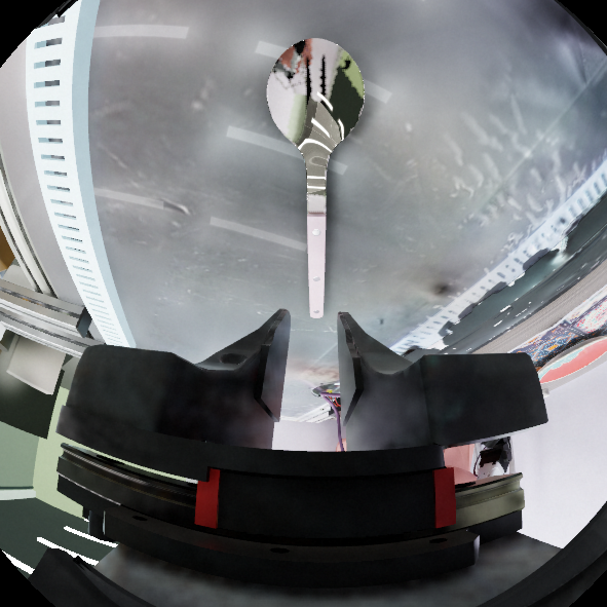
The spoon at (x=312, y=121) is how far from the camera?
The depth is 114mm.
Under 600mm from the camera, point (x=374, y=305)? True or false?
True.
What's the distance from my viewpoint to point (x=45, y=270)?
Looks like 208mm.
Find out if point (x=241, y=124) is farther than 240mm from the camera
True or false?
False.
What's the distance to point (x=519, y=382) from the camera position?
Approximately 30mm.
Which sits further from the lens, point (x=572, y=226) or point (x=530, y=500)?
point (x=530, y=500)
